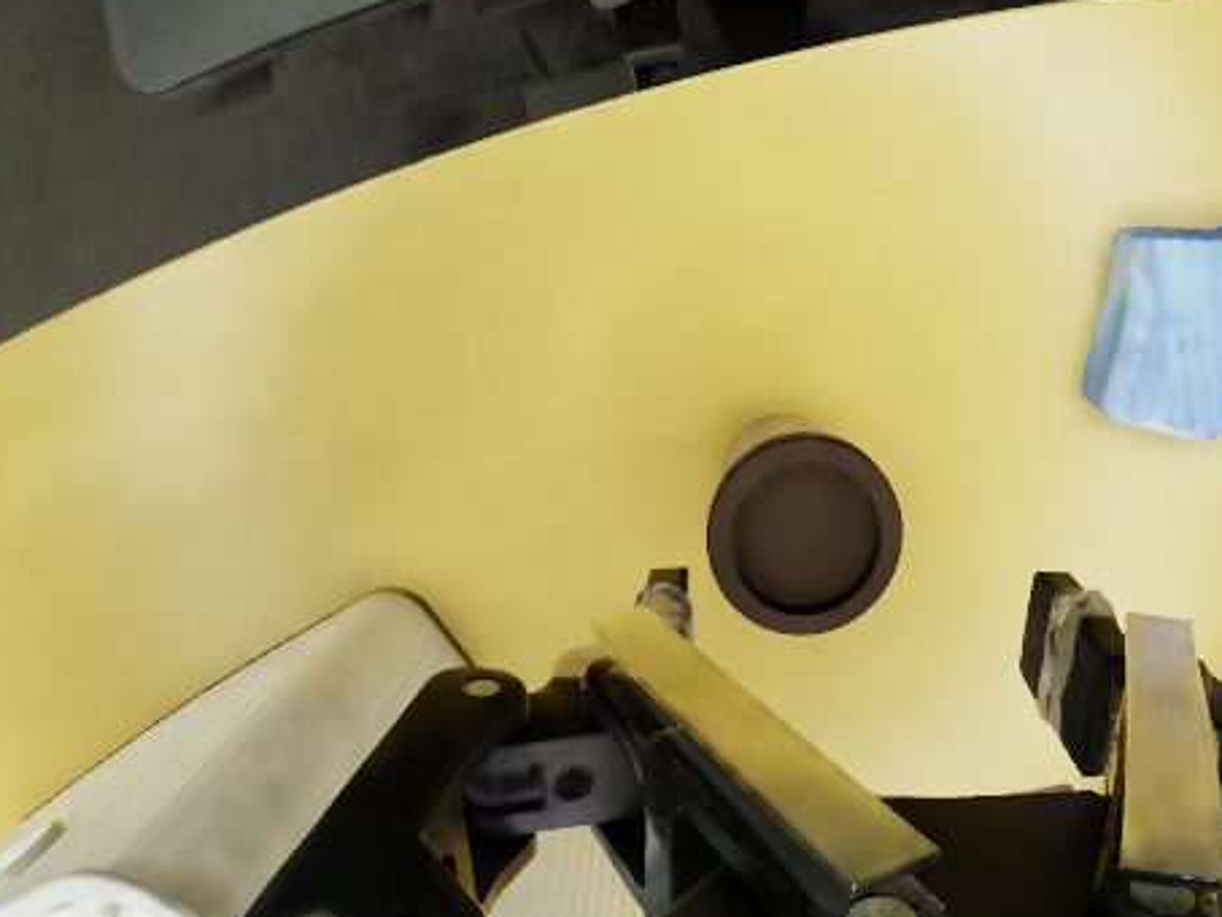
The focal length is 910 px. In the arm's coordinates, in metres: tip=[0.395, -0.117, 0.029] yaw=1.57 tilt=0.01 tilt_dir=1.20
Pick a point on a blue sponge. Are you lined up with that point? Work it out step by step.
Blue sponge: at (1188, 357)
Going straight down, the gripper lands at: (829, 531)
Offset right in the image ~ 0.111 m
Offset up in the image ~ 0.040 m
Image right, in the arm's axes = (cos(yaw), sin(yaw)) = (cos(1.57), sin(1.57)) = (0.001, 1.000)
Image up, in the arm's axes = (-sin(yaw), cos(yaw)) = (-1.000, 0.001)
Move = offset right * image right + offset up * image up = 0.111 * (0.001, 1.000) + 0.040 * (-1.000, 0.001) = (-0.040, 0.111) m
Target = tip + move = (0.395, -0.117) + (-0.040, 0.111) = (0.355, -0.006) m
Length of the move = sqrt((-0.040)**2 + 0.111**2) = 0.118 m
Lined up (within 0.02 m)? 0.118 >= 0.02, so no
